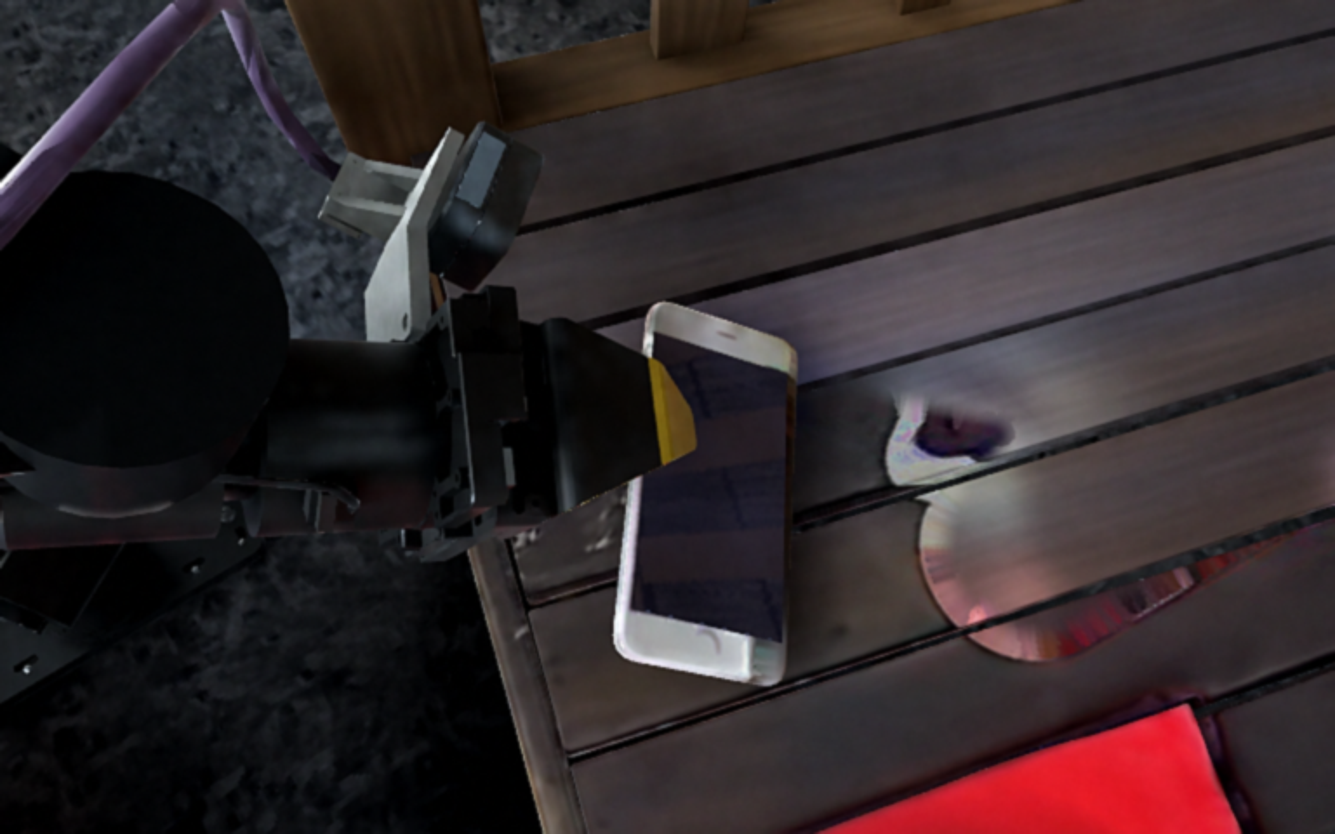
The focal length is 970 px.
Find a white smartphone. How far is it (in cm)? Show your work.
Location: (720, 600)
Opposite edges: (697, 674), (733, 323)
Size in pixels = √((733 - 697)² + (674 - 323)²) = 353 px
Actual size ≈ 13.0 cm
Depth = focal length · actual size / size in pixels = 970 · 13.0 / 353 = 35.7 cm
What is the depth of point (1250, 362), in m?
0.400
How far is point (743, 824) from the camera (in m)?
0.327
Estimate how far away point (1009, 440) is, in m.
0.383
